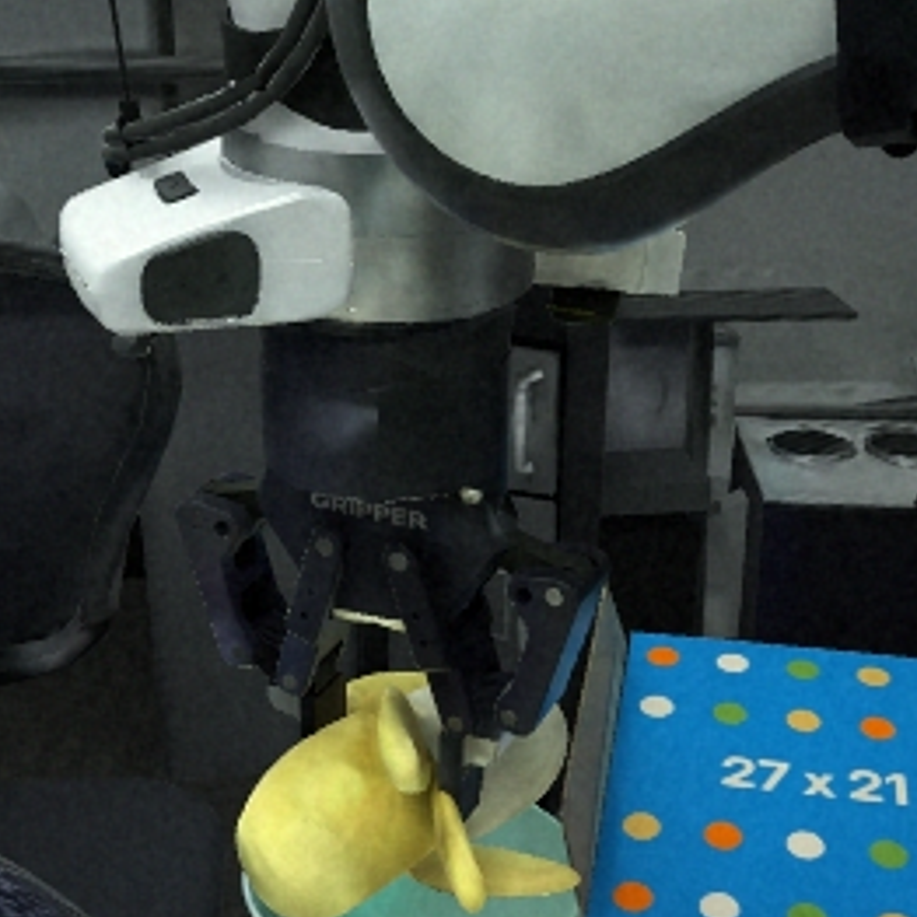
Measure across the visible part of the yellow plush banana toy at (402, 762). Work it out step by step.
True span ~ 7.4 cm
Opposite edges: (396, 672), (410, 877)
Span in pixels = sqrt((410 - 396)**2 + (877 - 672)**2) = 205 px
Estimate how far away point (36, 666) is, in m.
1.562
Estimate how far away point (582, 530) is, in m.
2.303
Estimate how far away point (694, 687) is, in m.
0.842
